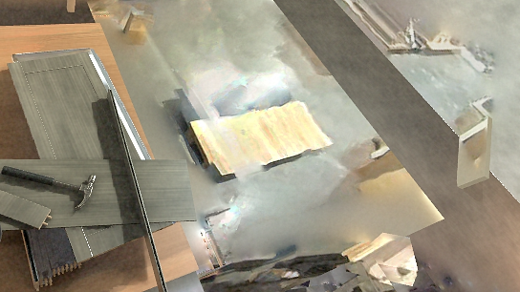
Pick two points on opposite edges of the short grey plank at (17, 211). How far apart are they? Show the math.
Real size ≈ 6.4 cm
Edge pixels: (14, 221), (23, 198)
Size in pixels = √((23 - 14)² + (221 - 198)²) = 25 px
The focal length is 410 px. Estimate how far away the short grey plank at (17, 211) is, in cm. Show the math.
Depth = focal length · real size / size in pixels = 410 · 6.4 / 25 = 105.0 cm
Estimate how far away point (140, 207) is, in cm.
119.2
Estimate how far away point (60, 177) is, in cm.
121.9
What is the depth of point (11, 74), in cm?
141.8
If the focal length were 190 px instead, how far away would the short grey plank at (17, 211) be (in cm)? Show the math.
Depth = focal length · real size / size in pixels = 190 · 6.4 / 25 = 48.6 cm
